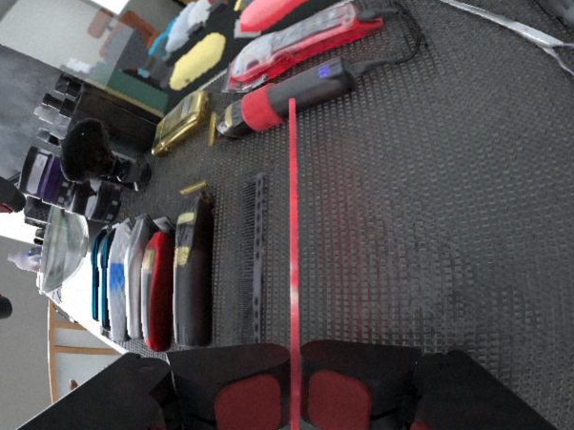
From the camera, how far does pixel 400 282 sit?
156mm

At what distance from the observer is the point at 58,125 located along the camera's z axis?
1.231ft

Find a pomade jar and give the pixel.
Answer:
[91, 186]

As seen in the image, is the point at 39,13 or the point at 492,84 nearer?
the point at 492,84

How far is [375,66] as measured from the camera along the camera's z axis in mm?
183

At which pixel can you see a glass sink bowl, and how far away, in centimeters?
[59,228], 47.9 centimeters

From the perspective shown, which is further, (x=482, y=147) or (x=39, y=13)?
(x=39, y=13)

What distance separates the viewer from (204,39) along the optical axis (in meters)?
0.29

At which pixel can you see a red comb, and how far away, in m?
(295, 381), 0.121 m

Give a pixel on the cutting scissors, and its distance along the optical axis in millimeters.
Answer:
(541, 40), 113 millimeters

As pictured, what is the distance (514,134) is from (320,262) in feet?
0.50

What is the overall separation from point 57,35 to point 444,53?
437mm

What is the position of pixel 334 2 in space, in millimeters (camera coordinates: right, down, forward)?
(50, -226, 244)

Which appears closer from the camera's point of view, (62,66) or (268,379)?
(268,379)

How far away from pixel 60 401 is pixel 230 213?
222mm

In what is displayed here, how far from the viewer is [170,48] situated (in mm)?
300

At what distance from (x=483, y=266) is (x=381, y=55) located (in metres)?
0.18

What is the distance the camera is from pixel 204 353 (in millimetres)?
117

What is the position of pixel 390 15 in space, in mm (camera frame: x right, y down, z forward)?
(94, -181, 204)

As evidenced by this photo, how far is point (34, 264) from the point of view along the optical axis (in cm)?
85.0

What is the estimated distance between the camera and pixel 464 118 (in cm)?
15.0
